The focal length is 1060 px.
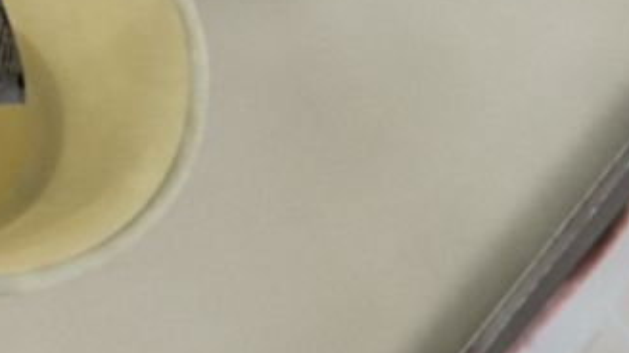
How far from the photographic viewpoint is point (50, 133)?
0.325 meters

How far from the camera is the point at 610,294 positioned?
424 mm

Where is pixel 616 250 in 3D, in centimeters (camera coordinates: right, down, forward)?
(12.3, 3.0, 42.7)

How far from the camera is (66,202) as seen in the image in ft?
0.949

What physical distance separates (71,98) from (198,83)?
0.086m

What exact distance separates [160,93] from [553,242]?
0.192 m

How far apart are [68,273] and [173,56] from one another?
5.6cm

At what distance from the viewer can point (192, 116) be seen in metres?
0.237

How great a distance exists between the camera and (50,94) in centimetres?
32.5

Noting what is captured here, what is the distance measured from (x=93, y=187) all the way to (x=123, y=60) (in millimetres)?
34

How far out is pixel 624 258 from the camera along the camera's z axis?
428 mm

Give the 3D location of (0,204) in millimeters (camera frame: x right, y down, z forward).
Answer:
(-92, 8, 319)

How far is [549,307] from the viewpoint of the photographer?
41.0cm

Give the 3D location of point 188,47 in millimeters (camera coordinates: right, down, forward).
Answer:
(-28, -29, 238)

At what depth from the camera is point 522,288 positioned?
15.19 inches

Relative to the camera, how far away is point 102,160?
0.285m
